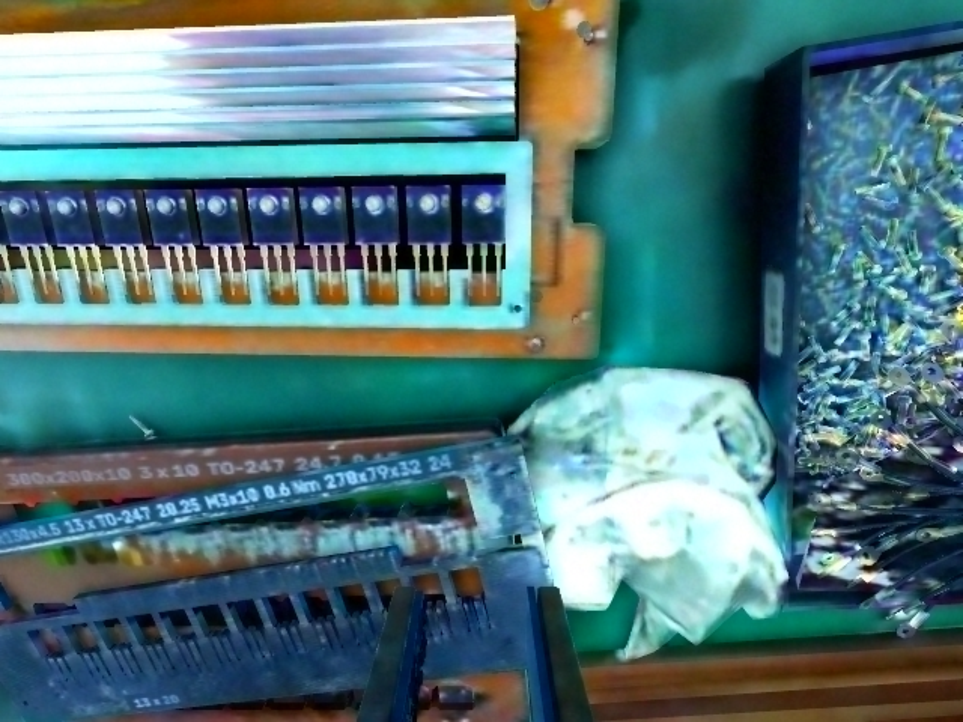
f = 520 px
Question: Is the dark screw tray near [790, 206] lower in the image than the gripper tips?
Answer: No.

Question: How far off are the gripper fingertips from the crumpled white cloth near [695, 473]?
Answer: The fingertips are 0.125 m from the crumpled white cloth.

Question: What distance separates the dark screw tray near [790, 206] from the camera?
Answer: Depth: 0.189 m.

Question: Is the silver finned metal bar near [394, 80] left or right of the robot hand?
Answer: Left.

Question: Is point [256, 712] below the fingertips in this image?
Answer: Yes.

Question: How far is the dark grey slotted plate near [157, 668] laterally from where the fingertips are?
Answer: 0.181 m left to line up with the dark grey slotted plate.

